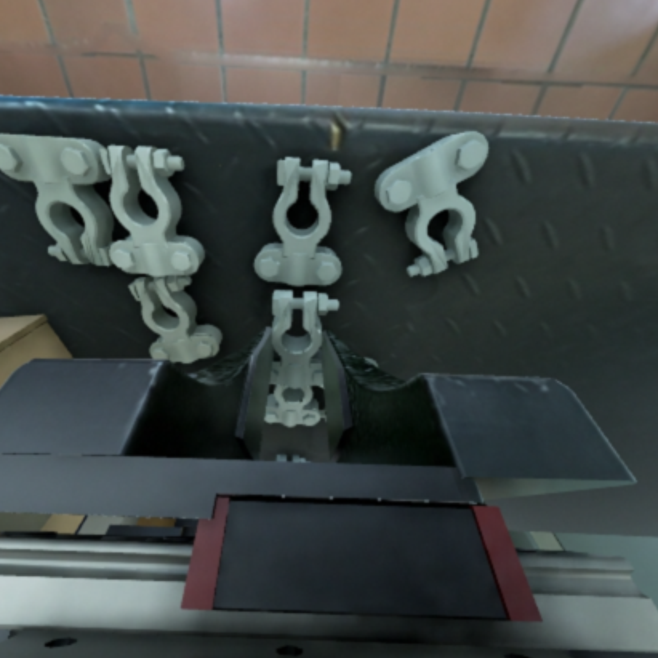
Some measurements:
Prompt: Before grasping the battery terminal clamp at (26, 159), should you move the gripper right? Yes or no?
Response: No.

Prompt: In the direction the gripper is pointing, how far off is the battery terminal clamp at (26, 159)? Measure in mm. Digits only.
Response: 36

